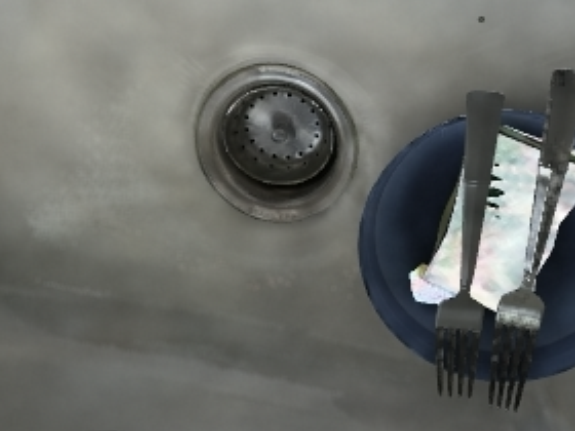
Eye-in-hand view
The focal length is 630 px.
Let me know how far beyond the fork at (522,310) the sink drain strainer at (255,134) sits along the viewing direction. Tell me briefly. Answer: Just about 105mm.
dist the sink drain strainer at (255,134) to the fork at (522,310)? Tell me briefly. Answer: I get 229mm.
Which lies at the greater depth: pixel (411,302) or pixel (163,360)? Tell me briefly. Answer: Pixel (163,360) is the farther one.
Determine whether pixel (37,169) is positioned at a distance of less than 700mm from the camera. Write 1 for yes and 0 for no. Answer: 1
